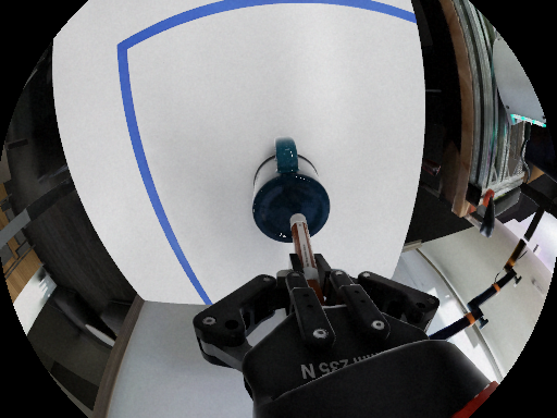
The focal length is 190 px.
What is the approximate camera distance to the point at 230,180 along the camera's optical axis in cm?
30.3

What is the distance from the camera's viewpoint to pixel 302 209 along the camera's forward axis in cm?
23.1

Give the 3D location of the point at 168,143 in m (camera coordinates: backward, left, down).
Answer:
(-0.266, 0.177, -0.106)

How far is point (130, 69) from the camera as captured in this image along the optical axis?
0.19 metres

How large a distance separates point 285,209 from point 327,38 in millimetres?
256

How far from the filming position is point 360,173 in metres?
0.30

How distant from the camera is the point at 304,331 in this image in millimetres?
65

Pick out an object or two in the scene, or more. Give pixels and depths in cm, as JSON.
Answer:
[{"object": "brown marker", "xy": [301, 230], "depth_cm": 18.8}, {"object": "dark teal mug", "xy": [288, 183], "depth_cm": 21.1}]

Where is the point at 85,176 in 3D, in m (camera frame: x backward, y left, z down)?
(-0.274, 0.427, -0.071)

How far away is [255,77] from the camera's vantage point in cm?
22.9

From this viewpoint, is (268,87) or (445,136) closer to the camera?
(268,87)

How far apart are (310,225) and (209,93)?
235 millimetres

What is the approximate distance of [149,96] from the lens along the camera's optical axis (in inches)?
8.82

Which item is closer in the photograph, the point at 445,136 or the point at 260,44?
the point at 260,44

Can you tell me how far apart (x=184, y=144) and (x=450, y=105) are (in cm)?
50.8

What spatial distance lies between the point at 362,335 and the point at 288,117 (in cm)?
27.0

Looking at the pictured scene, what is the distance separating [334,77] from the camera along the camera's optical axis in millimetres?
230

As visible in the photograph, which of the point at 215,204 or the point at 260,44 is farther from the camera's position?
the point at 215,204
